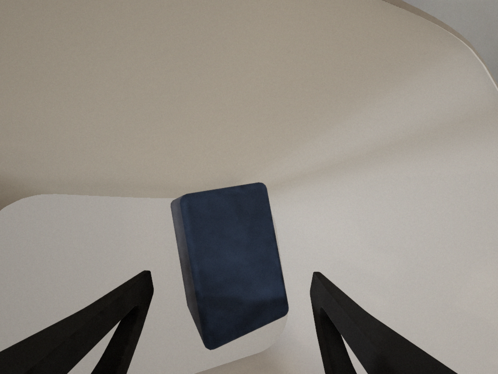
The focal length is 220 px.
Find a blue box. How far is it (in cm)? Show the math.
Location: (243, 240)
Edges: (216, 189), (243, 335)
Size in the image = √((243 − 216)² + (335 − 189)²) = 148 px
Physical size ≈ 6.8 cm
Depth = focal length × physical size ÷ size in the image = 220 × 6.8 ÷ 148 = 10.1 cm
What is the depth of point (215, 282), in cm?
10.1
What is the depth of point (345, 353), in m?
0.085
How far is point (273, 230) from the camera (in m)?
0.116
